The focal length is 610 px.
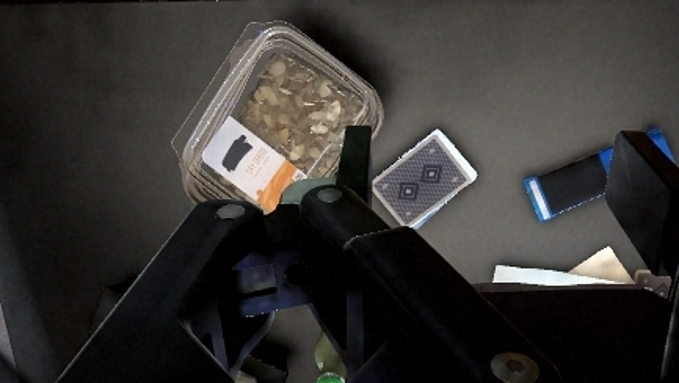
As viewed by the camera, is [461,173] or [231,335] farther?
[461,173]

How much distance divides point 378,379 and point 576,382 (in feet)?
0.086

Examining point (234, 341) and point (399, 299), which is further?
point (234, 341)

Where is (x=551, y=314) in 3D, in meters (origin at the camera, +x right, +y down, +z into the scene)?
(0.033, 0.019, 0.092)

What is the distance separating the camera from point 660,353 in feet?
0.270

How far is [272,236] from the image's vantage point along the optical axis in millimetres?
118

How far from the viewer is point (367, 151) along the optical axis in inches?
5.72

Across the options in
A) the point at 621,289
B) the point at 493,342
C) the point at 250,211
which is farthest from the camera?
the point at 250,211

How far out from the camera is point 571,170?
59.5 cm

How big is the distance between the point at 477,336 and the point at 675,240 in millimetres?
74

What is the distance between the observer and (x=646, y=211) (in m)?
0.137

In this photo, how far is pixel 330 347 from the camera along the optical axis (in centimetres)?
58.6

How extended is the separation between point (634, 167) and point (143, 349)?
11.8 cm

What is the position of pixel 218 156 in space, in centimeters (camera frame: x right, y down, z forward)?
(-10.9, -3.2, 57.8)

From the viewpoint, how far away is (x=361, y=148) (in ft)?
0.481

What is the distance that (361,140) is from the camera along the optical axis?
0.494ft

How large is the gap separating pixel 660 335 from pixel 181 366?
0.068m

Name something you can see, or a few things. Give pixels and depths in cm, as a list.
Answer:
- napkin (601,270): 63.1 cm
